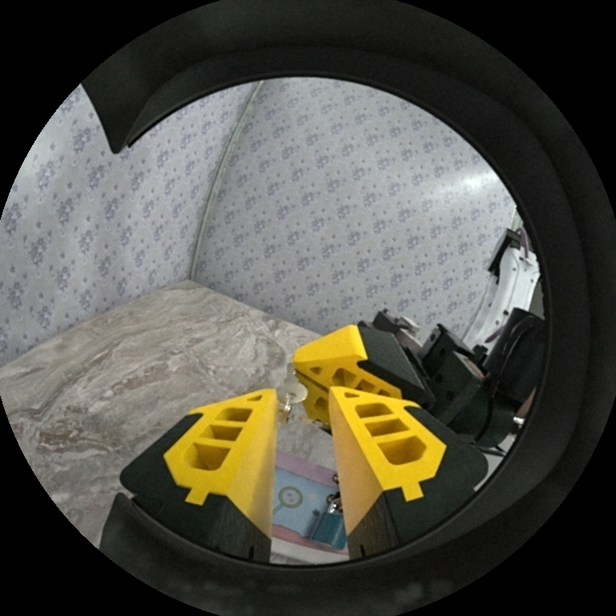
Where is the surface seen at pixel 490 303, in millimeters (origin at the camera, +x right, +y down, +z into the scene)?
(312, -8, 287)

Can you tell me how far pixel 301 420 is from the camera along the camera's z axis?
0.087 meters

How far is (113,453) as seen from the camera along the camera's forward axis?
0.153 meters

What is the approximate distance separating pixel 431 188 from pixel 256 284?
2.120ft

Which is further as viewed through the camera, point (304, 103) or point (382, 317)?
point (304, 103)

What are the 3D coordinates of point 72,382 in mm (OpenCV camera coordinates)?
(-370, 118, 188)

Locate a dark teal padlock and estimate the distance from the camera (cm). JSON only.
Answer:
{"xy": [324, 530], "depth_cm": 9.3}

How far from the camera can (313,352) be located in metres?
0.116

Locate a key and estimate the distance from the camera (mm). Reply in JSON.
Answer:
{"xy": [288, 385], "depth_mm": 100}

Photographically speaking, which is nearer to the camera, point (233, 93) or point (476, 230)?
point (233, 93)

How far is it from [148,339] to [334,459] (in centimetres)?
41.5

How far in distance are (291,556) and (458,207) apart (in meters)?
0.866

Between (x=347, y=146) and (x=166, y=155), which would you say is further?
(x=347, y=146)

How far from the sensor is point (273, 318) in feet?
2.217

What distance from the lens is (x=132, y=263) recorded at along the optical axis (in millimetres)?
430

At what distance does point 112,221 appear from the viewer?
316mm

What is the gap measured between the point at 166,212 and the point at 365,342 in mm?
619

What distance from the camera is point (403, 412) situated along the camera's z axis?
59 millimetres

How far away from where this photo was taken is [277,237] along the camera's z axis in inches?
25.74
